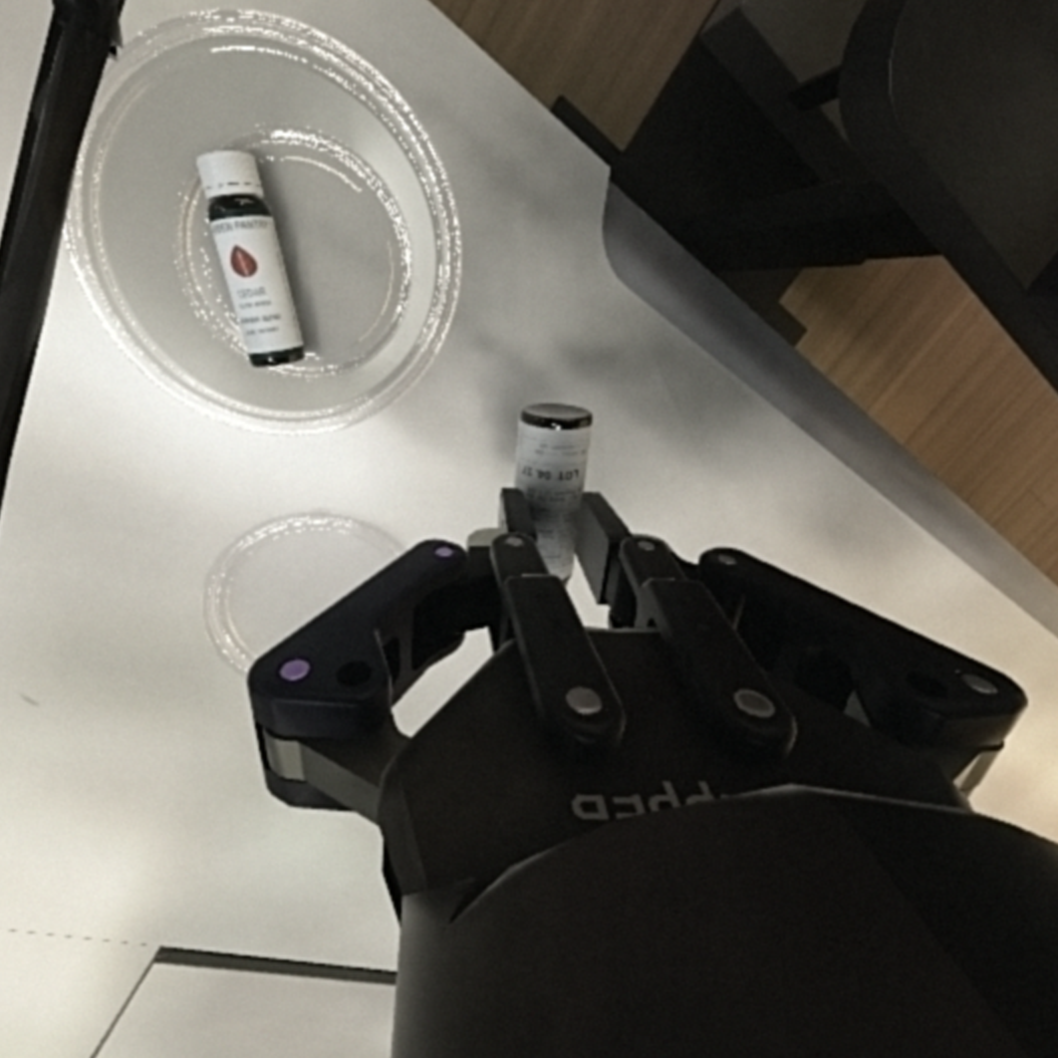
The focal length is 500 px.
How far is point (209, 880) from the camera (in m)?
0.36
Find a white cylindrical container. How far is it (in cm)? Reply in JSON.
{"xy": [270, 326], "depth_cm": 20.5}
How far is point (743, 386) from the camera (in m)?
0.29
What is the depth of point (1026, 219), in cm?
21.5
